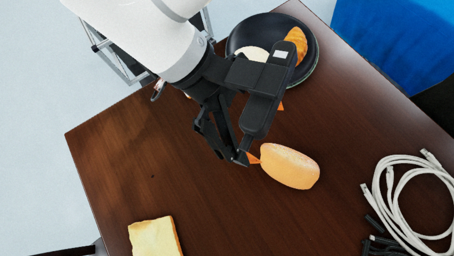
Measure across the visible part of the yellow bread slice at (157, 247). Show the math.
Actual size ~ 10.2 cm
Edges: (132, 254), (179, 242)
Apparent size = sqrt((179 - 132)**2 + (254 - 242)**2) = 49 px
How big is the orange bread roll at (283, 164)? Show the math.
Actual size ~ 13.3 cm
Edges: (260, 154), (317, 179)
Apparent size = sqrt((317 - 260)**2 + (179 - 154)**2) = 62 px
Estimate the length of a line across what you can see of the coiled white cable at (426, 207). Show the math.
Actual size ~ 18.0 cm
Edges: (398, 242), (451, 177)
Apparent size = sqrt((451 - 398)**2 + (242 - 177)**2) = 84 px
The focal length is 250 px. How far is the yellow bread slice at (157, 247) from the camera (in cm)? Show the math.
Depth = focal length * actual size / apparent size = 250 * 10.2 / 49 = 52.0 cm
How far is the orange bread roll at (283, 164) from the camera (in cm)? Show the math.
Depth = focal length * actual size / apparent size = 250 * 13.3 / 62 = 53.6 cm
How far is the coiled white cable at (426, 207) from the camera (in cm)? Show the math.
Depth = focal length * actual size / apparent size = 250 * 18.0 / 84 = 53.6 cm
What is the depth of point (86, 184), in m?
0.61
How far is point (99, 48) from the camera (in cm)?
104.5
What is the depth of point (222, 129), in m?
0.42
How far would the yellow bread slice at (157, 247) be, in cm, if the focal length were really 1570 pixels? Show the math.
Depth = focal length * actual size / apparent size = 1570 * 10.2 / 49 = 326.8 cm
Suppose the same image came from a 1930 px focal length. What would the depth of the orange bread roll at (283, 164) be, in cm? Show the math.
Depth = focal length * actual size / apparent size = 1930 * 13.3 / 62 = 414.0 cm
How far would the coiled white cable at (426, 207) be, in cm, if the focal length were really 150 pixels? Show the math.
Depth = focal length * actual size / apparent size = 150 * 18.0 / 84 = 32.1 cm
